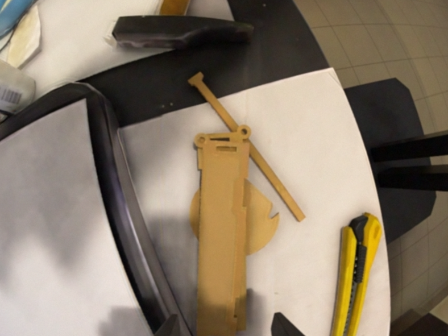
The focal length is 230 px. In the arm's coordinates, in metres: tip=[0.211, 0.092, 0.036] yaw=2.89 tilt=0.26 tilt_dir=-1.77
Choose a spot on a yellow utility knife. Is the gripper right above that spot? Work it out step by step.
Yellow utility knife: at (364, 233)
Where the gripper would land: (224, 293)
Offset right in the picture: about 0.094 m
Offset up in the picture: about 0.033 m
Picture right, in the arm's axes = (cos(yaw), sin(yaw)) = (cos(2.89), sin(2.89)) = (-0.969, 0.249)
Picture up, in the arm's axes = (-sin(yaw), cos(yaw)) = (-0.249, -0.969)
Move = offset right * picture right + offset up * picture up = 0.094 * (-0.969, 0.249) + 0.033 * (-0.249, -0.969) = (-0.099, -0.009) m
Goal = tip + move = (0.211, 0.092) + (-0.099, -0.009) = (0.112, 0.083) m
Distance to move = sqrt((-0.099)^2 + (-0.009)^2) = 0.099 m
Lined up (within 0.02 m)? 0.099 >= 0.02, so no
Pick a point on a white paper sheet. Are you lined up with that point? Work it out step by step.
White paper sheet: at (57, 304)
Where the gripper would land: (224, 293)
Offset right in the picture: about -0.107 m
Offset up in the picture: about -0.011 m
Picture right, in the arm's axes = (cos(yaw), sin(yaw)) = (cos(2.89), sin(2.89)) = (-0.969, 0.249)
Picture up, in the arm's axes = (-sin(yaw), cos(yaw)) = (-0.249, -0.969)
Move = offset right * picture right + offset up * picture up = -0.107 * (-0.969, 0.249) + (-0.011) * (-0.249, -0.969) = (0.106, -0.016) m
Goal = tip + move = (0.211, 0.092) + (0.106, -0.016) = (0.317, 0.076) m
Distance to move = sqrt(0.106^2 + (-0.016)^2) = 0.107 m
Lined up (within 0.02 m)? 0.107 >= 0.02, so no
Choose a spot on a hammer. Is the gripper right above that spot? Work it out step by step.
Hammer: at (162, 33)
Where the gripper would land: (224, 293)
Offset right in the picture: about -0.039 m
Offset up in the picture: about 0.161 m
Picture right, in the arm's axes = (cos(yaw), sin(yaw)) = (cos(2.89), sin(2.89)) = (-0.969, 0.249)
Picture up, in the arm's axes = (-sin(yaw), cos(yaw)) = (-0.249, -0.969)
Move = offset right * picture right + offset up * picture up = -0.039 * (-0.969, 0.249) + 0.161 * (-0.249, -0.969) = (-0.002, -0.166) m
Goal = tip + move = (0.211, 0.092) + (-0.002, -0.166) = (0.209, -0.074) m
Distance to move = sqrt((-0.002)^2 + (-0.166)^2) = 0.166 m
Lined up (within 0.02 m)? 0.166 >= 0.02, so no
